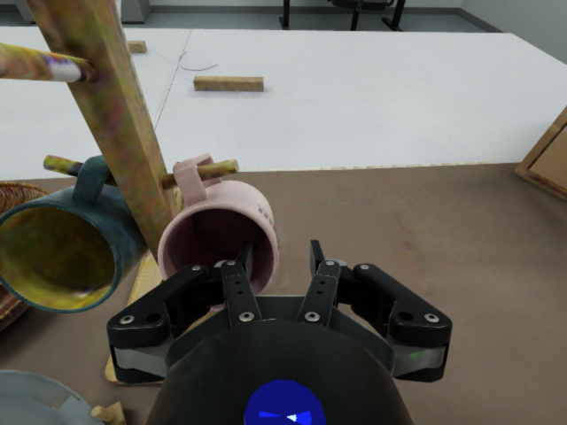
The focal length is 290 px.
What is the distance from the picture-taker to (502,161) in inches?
23.91

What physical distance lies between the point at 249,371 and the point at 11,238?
22.1 cm

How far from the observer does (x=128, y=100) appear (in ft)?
0.488

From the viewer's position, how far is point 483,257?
0.444 meters

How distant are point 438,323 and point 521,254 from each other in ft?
1.485

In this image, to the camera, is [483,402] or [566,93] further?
[566,93]

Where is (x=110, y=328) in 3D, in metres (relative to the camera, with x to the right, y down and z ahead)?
(-0.067, 0.045, 0.114)

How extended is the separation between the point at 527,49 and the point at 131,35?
4.566ft

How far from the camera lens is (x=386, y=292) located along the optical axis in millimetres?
138

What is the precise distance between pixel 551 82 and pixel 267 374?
3.977 ft

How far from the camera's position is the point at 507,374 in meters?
0.337

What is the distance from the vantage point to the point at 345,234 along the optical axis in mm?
463

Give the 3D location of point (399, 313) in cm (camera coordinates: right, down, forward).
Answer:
(4.8, 4.2, 12.1)

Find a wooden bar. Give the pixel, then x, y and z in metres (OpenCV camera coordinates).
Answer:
[243, 86], at (-0.103, -0.323, 0.753)

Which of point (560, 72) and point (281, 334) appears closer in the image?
point (281, 334)

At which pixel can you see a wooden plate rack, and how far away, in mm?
[108,416], 268 mm

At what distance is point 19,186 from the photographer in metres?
0.454

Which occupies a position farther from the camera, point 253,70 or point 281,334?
point 253,70

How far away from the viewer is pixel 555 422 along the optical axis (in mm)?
308
